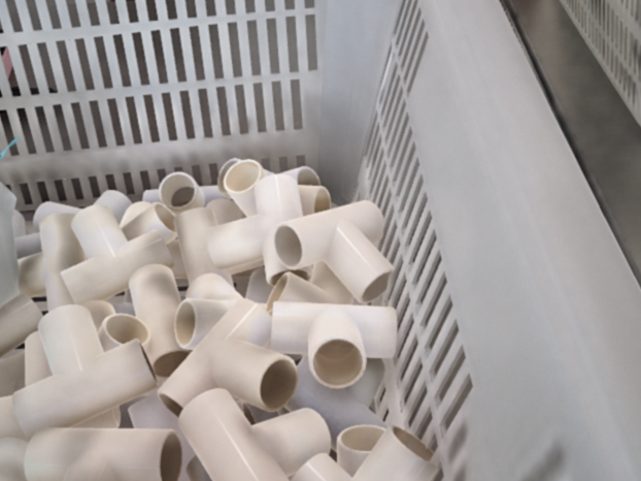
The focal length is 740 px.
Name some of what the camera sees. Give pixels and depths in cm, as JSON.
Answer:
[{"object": "white fitting", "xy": [55, 402], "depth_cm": 23.5}, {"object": "white basket", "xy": [481, 149], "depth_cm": 19.9}]

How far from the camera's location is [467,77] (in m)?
0.214

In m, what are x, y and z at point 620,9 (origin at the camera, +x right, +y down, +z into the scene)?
(0.164, -0.126, 0.404)

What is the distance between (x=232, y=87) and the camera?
35.1 centimetres

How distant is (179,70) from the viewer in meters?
0.490

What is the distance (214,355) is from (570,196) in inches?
4.99

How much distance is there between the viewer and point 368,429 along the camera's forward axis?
0.236 metres

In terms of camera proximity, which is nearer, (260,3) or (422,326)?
(422,326)

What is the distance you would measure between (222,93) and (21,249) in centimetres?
17.8

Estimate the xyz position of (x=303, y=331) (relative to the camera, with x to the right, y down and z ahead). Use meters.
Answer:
(-0.006, 0.031, 0.251)

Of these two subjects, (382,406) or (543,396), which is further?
(382,406)

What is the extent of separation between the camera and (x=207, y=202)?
35.8 cm

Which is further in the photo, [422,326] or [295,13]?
[295,13]

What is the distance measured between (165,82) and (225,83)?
145 mm

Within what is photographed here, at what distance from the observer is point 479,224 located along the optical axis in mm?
193

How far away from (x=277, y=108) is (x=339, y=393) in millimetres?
247

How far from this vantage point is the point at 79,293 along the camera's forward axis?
0.297 m

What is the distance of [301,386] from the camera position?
240 mm
